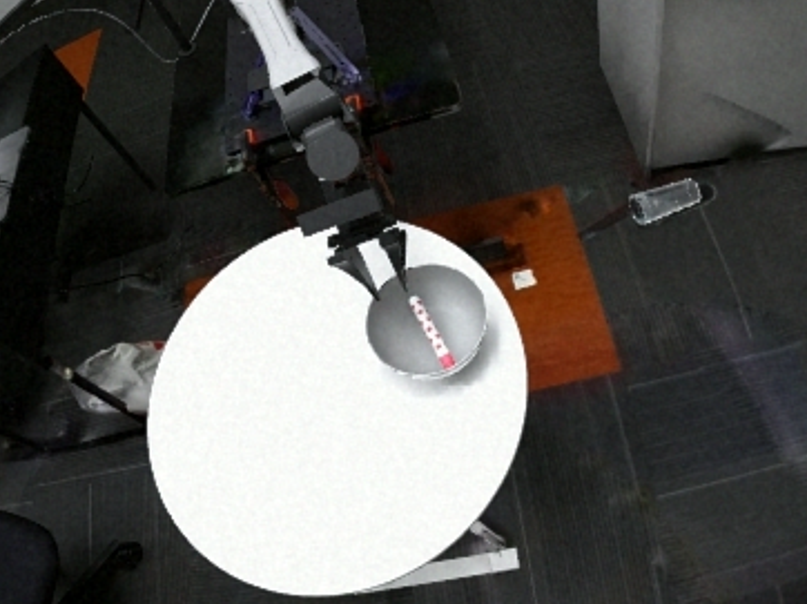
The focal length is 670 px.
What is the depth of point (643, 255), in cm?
171.0
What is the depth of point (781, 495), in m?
1.379
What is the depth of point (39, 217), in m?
1.525
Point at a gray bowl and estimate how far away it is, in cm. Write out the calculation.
Location: (395, 326)
Endpoints: (365, 320), (488, 320)
Size in pixels = 488 − 365 = 123 px
Physical size ≈ 17.2 cm
Depth = focal length × physical size ÷ size in pixels = 670 × 17.2 ÷ 123 = 93.7 cm
